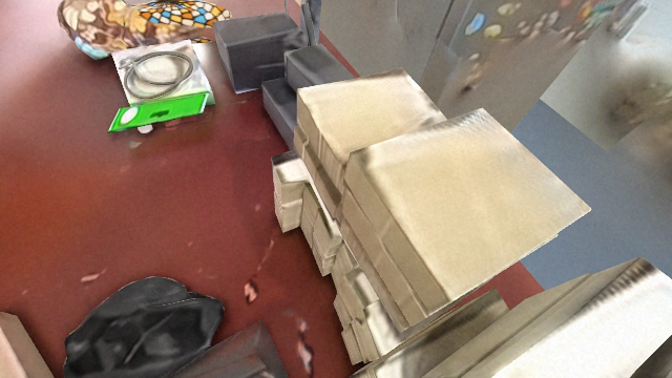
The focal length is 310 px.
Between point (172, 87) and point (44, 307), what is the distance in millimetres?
317

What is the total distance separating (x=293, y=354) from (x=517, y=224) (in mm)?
246

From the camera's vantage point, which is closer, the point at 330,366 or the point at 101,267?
the point at 330,366

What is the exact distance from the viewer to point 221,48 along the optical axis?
1.639 ft

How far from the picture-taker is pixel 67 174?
0.395 metres

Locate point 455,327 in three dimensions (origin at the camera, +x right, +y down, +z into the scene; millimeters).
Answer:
(95, 110, 243)

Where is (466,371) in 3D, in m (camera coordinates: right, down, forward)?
(0.069, 0.096, 0.161)

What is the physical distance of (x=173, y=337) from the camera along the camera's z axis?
0.286 meters

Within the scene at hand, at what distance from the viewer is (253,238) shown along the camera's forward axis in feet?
1.233

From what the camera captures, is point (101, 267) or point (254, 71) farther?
point (254, 71)

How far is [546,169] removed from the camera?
0.217 m

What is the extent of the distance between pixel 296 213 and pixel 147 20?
1.473 feet

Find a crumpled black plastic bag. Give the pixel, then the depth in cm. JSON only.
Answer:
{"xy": [132, 316], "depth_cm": 29.2}

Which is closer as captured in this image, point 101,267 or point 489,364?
point 489,364

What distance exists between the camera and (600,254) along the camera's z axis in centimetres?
133.5

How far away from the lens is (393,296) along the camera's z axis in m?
0.218

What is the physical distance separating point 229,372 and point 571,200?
0.304 m

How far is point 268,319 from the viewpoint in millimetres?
326
